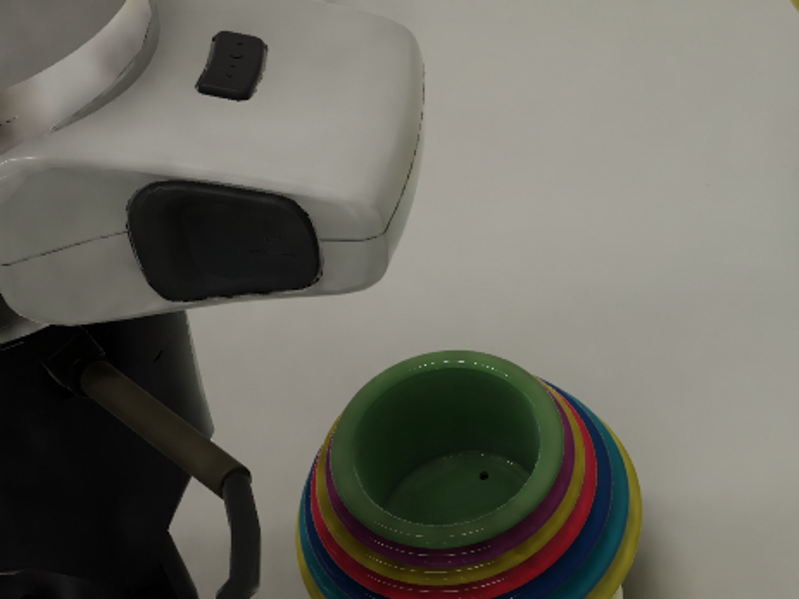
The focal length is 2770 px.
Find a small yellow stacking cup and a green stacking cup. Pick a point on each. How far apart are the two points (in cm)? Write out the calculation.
Small yellow stacking cup: pixel (359, 551), depth ≈ 64.5 cm
Green stacking cup: pixel (401, 492), depth ≈ 68.3 cm
Difference in the image plane ≈ 1.6 cm
Depth difference = 68.3 - 64.5 = 3.8 cm
Total distance = sqrt(difference in the image plane^2 + depth difference^2) = sqrt(1.6^2 + 3.8^2) = 4.1 cm
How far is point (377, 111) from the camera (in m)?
0.484
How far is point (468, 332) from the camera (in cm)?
76.3
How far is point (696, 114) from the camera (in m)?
0.795
